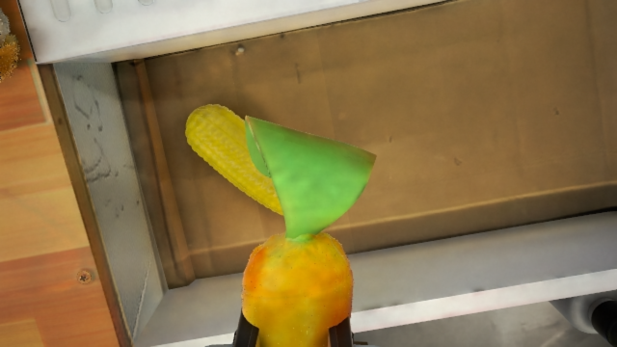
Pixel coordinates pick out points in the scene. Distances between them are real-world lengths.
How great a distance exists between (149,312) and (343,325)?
0.18m

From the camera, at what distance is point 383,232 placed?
0.33m

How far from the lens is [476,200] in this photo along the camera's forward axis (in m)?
0.33

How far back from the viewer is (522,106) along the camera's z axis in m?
0.31

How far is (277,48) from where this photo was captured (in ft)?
1.04

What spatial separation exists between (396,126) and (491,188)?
0.242 ft

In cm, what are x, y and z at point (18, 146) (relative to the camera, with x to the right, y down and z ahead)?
(-13.0, -1.2, 22.5)

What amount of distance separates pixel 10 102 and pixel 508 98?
0.27m

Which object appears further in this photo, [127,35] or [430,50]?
[430,50]

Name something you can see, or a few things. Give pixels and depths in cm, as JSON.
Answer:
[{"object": "orange carrot", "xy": [288, 281], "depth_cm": 14.9}]

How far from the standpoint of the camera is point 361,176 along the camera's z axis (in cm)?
16.7

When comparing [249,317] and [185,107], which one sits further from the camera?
[185,107]

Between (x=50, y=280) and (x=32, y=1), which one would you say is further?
(x=50, y=280)

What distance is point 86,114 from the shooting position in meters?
0.26

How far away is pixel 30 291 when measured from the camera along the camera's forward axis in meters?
0.24

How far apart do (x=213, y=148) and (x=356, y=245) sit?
0.12 meters

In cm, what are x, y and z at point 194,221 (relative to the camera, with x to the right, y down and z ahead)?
(-7.5, 3.1, 32.9)

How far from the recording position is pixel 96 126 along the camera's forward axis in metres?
0.27
